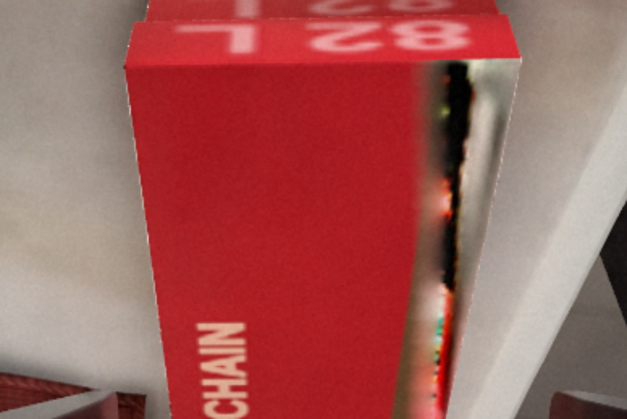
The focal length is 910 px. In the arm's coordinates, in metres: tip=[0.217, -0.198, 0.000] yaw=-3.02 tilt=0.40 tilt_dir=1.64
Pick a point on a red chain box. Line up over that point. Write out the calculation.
Red chain box: pixel (354, 343)
Going straight down, the gripper lands at: (328, 312)
Offset right in the picture ~ 0.005 m
Offset up in the picture ~ -0.009 m
Picture right, in the arm's axes = (cos(yaw), sin(yaw)) = (cos(-3.02), sin(-3.02)) = (-0.993, -0.121)
Picture up, in the arm's axes = (-sin(yaw), cos(yaw)) = (0.121, -0.993)
Move = offset right * picture right + offset up * picture up = 0.005 * (-0.993, -0.121) + (-0.009) * (0.121, -0.993) = (-0.006, 0.008) m
Goal = tip + move = (0.217, -0.198) + (-0.006, 0.008) = (0.211, -0.190) m
Distance to move = sqrt((-0.006)**2 + 0.008**2) = 0.010 m
Lined up before moving (within 0.02 m)? 0.010 < 0.02, so yes
